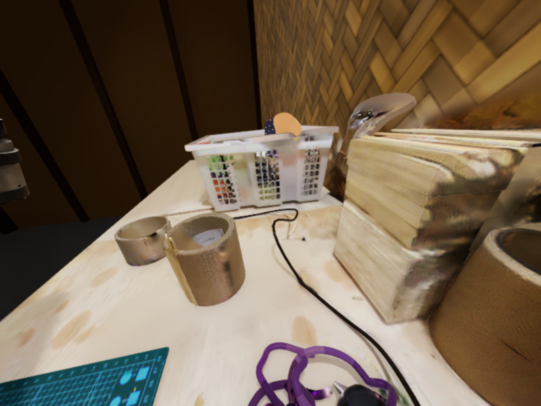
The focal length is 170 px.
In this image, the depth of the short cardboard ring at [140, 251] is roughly 29.9 centimeters.
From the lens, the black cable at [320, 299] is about 23.1 centimeters away.
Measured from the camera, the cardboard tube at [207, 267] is 20.6 centimeters away.
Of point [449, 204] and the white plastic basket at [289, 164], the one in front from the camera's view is point [449, 204].
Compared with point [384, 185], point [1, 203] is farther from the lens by 4.9 centimeters.
